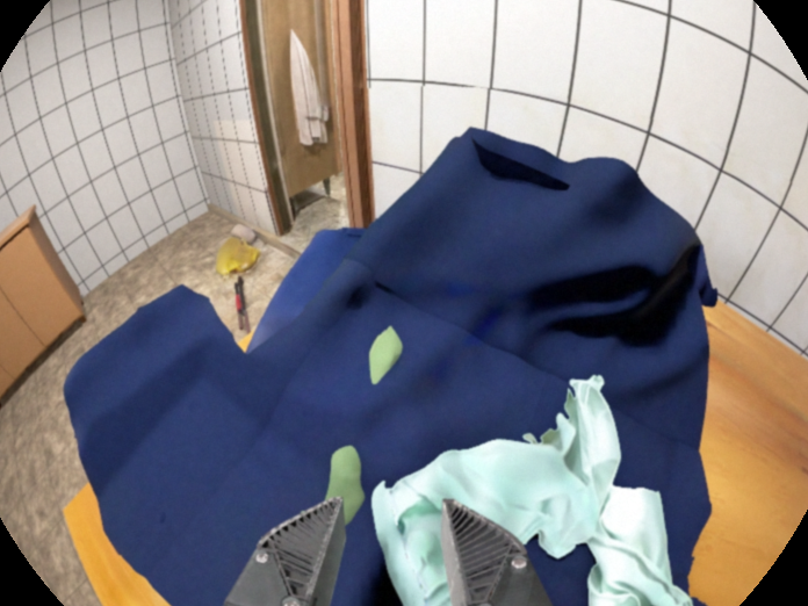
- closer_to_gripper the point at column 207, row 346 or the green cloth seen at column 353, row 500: The green cloth seen at column 353, row 500.
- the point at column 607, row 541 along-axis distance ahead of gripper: 20 millimetres.
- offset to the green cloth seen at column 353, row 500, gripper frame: Left by 26 millimetres, down by 27 millimetres and forward by 49 millimetres.
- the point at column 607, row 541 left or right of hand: Right.
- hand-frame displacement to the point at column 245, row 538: Left by 96 millimetres, down by 55 millimetres and forward by 25 millimetres.
